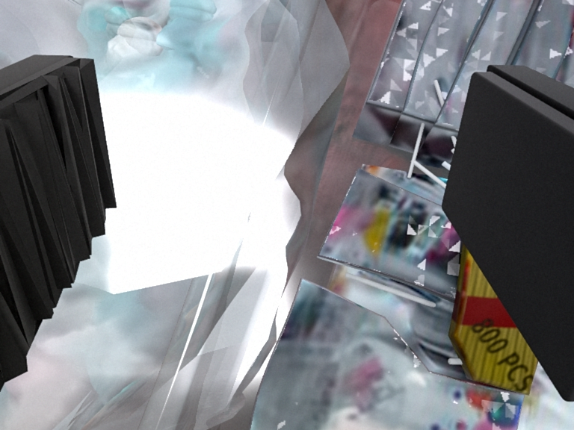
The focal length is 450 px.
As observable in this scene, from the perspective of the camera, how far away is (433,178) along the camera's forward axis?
29.9 cm

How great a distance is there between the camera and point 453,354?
0.274 metres

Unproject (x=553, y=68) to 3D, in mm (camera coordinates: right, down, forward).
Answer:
(181, -100, 308)

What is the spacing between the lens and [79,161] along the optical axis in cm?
7.2

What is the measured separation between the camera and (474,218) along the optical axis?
76 mm

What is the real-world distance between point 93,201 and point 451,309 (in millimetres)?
253

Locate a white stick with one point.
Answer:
(426, 301)

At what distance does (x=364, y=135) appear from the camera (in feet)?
1.149

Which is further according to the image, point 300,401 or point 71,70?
point 300,401

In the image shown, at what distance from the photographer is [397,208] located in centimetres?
28.7

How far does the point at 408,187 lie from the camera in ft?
0.993

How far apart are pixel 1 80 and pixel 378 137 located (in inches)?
12.20

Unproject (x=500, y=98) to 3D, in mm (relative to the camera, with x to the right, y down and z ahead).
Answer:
(32, -17, 67)

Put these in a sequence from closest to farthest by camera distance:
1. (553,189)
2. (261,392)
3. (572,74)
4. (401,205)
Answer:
1. (553,189)
2. (261,392)
3. (401,205)
4. (572,74)

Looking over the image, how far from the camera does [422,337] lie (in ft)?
0.915

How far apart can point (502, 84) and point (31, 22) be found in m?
0.305

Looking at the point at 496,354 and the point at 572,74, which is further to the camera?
the point at 572,74

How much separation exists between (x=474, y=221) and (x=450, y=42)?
271 millimetres
